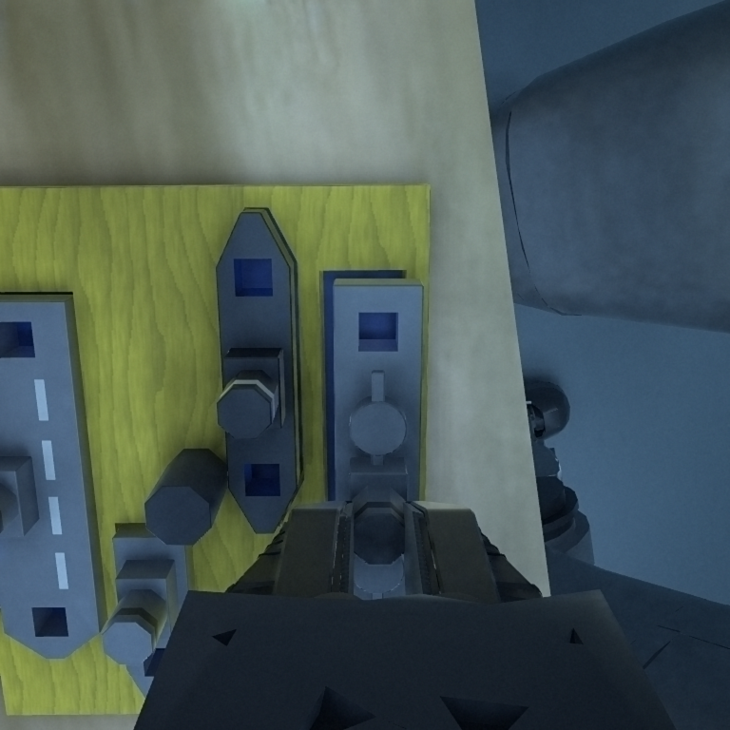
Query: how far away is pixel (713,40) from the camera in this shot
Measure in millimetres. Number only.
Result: 194
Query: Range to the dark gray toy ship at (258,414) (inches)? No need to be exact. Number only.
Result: 6
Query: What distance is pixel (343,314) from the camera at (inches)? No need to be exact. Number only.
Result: 6
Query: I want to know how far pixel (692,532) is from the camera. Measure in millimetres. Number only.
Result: 925
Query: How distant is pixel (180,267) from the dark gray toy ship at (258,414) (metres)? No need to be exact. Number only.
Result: 0.04
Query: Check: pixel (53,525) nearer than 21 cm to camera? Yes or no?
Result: Yes
